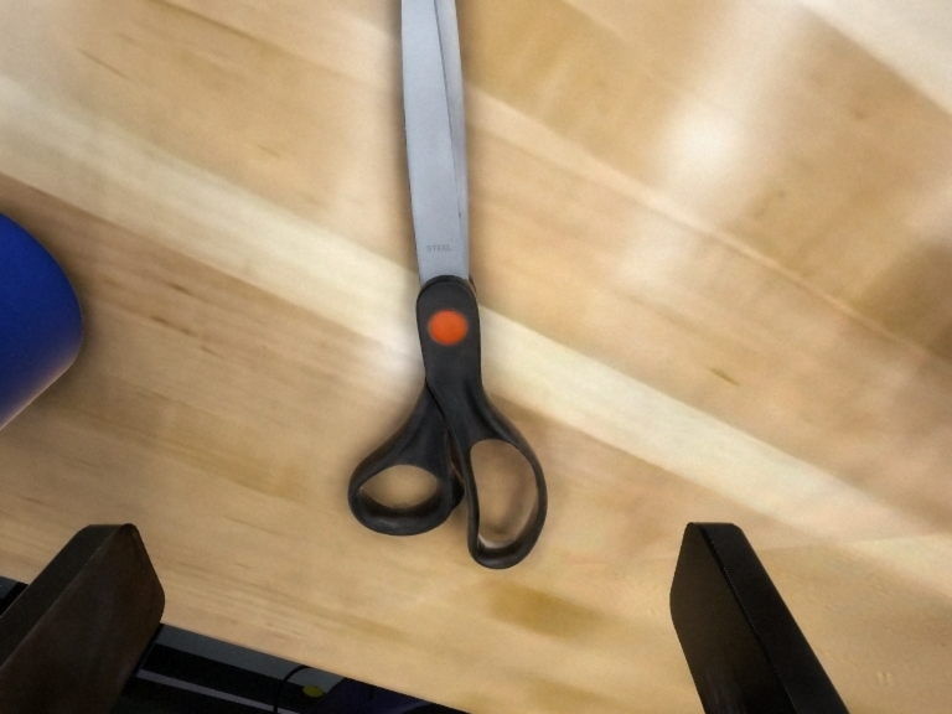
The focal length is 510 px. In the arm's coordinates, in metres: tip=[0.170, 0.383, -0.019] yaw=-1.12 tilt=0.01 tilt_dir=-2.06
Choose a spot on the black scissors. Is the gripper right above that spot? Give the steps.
Black scissors: at (419, 439)
Where the gripper would land: (442, 351)
Error right in the picture ≈ -0.009 m
Error up in the picture ≈ -0.035 m
Picture right, in the arm's axes = (cos(yaw), sin(yaw)) = (cos(-1.12), sin(-1.12)) = (0.436, -0.900)
Picture up, in the arm's axes = (-sin(yaw), cos(yaw)) = (0.900, 0.436)
Move = error right * picture right + error up * picture up = -0.009 * (0.436, -0.900) + (-0.035) * (0.900, 0.436) = (-0.035, -0.007) m
Goal = tip + move = (0.170, 0.383) + (-0.035, -0.007) = (0.135, 0.376) m
Distance to move = sqrt((-0.035)^2 + (-0.007)^2) = 0.036 m
Lined up (within 0.02 m)? 0.036 >= 0.02, so no
